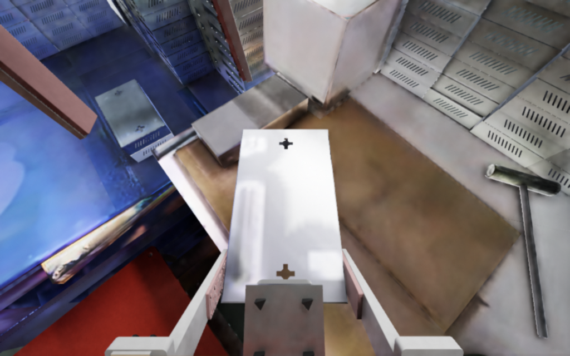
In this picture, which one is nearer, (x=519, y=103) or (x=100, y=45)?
(x=519, y=103)

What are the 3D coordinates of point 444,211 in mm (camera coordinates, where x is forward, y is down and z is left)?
(313, 46, -223)

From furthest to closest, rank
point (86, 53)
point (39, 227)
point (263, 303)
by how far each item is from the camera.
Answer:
point (86, 53) > point (39, 227) > point (263, 303)

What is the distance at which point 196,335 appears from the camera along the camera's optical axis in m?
0.124

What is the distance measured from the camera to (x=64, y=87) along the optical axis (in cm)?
12.6

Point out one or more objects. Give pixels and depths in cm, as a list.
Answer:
- grey metal block (230,120): 33.5 cm

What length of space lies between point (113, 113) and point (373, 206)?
0.535 metres

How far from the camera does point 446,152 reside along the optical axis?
0.358 meters

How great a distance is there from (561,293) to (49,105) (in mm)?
517

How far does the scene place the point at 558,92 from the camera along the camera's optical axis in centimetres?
26.5

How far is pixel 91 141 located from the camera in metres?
0.508

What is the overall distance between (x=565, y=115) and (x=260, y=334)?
16.65 inches

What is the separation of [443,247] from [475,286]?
0.052 m

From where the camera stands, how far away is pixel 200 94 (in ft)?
1.851

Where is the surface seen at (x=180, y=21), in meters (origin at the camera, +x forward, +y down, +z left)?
(0.466, -0.325, 0.218)

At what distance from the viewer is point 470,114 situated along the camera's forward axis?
14.15 inches

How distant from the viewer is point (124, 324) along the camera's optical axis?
51.8cm

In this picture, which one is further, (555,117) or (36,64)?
(555,117)
